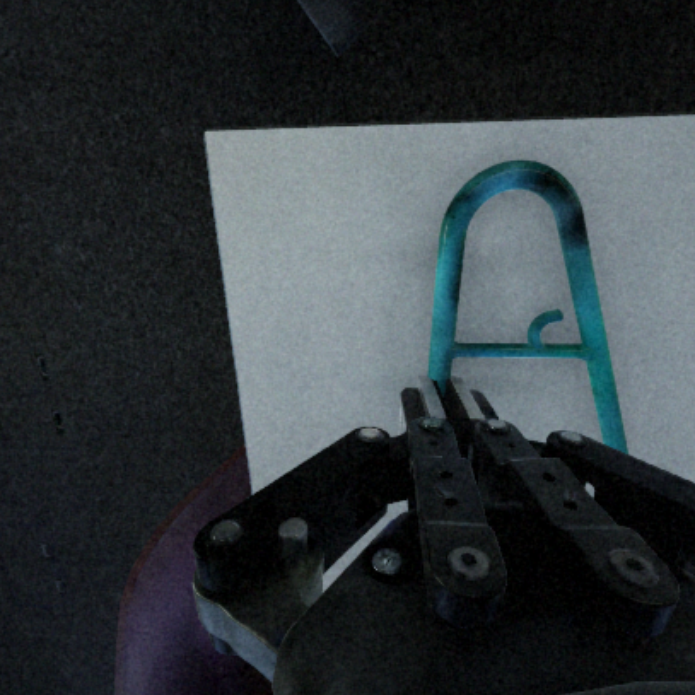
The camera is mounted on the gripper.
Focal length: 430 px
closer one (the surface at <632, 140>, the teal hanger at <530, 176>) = The teal hanger at <530, 176>.
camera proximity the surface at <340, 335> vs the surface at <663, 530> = The surface at <663, 530>.
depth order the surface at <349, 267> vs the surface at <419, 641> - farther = The surface at <349, 267>.
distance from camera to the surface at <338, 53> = 74 cm.
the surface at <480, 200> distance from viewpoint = 14 cm.
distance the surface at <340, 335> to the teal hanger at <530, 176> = 10 cm.
